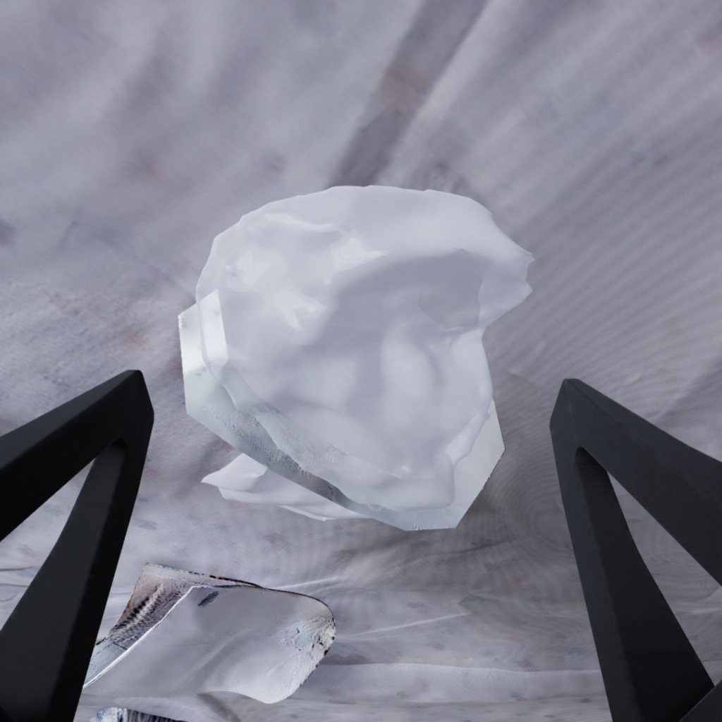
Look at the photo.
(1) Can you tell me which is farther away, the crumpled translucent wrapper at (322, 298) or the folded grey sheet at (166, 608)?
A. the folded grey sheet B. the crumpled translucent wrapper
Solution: A
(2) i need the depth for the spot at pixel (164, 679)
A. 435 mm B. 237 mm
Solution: B
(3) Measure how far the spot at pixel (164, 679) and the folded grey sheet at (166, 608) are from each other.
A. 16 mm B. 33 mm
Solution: B
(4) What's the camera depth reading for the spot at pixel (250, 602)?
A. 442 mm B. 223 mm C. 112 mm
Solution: B
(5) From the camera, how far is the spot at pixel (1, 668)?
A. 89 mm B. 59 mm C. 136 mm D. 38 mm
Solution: A
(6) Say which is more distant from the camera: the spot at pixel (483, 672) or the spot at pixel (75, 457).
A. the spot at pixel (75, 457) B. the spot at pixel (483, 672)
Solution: B
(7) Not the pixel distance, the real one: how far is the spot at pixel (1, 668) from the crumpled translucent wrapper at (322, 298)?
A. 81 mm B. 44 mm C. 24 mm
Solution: A
